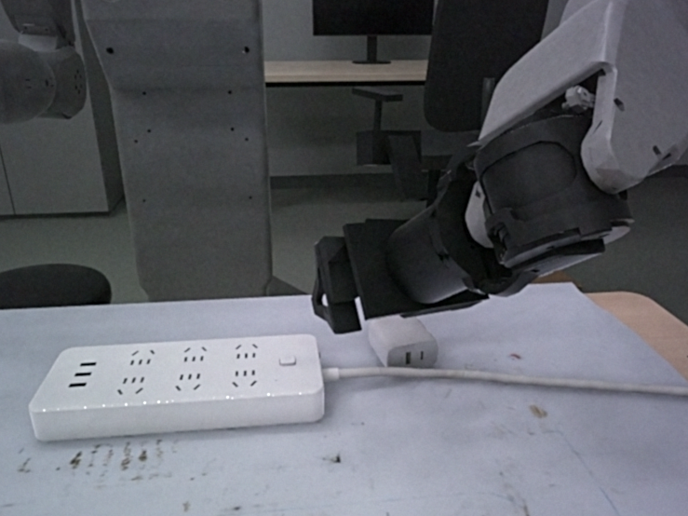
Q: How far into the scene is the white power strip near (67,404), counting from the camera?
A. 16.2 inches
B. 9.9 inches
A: A
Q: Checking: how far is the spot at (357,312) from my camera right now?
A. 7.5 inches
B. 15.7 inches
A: B
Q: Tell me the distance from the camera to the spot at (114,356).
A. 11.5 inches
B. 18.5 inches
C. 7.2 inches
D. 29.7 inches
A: B
